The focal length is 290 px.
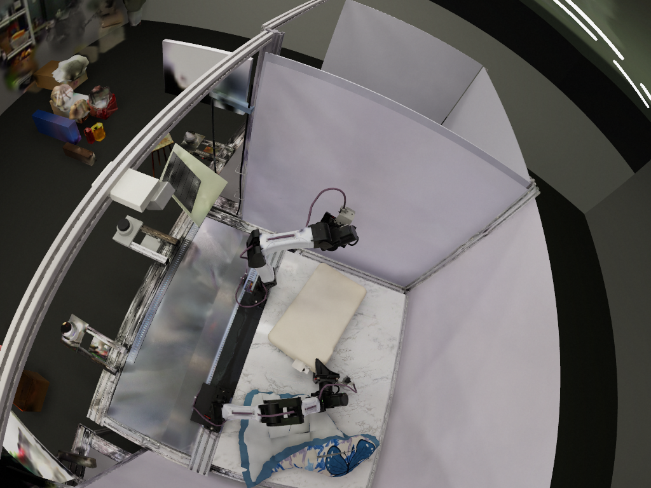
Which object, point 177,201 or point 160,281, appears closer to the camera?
point 177,201

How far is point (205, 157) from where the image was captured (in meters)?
1.640

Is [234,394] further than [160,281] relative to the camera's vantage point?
No

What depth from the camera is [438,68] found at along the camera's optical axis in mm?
1660

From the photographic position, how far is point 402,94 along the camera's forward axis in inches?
75.42

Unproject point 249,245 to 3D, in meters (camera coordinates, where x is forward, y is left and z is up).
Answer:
(1.022, 0.270, -0.006)

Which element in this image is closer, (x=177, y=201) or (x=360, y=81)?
(x=177, y=201)

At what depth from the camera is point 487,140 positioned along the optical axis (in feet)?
4.154

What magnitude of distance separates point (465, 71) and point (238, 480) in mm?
2653

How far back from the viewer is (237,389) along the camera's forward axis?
1.121 meters

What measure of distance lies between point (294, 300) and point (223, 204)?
0.658m

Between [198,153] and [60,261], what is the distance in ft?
4.969

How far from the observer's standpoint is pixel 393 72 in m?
1.788

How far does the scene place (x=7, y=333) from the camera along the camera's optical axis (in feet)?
0.664

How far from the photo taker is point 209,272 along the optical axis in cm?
133.4

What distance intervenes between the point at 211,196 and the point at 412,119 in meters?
0.812

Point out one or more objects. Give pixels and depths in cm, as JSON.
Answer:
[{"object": "cream pillow", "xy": [302, 319], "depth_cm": 128.4}]

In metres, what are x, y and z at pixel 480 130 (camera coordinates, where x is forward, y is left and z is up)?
(1.359, -0.841, 0.614)
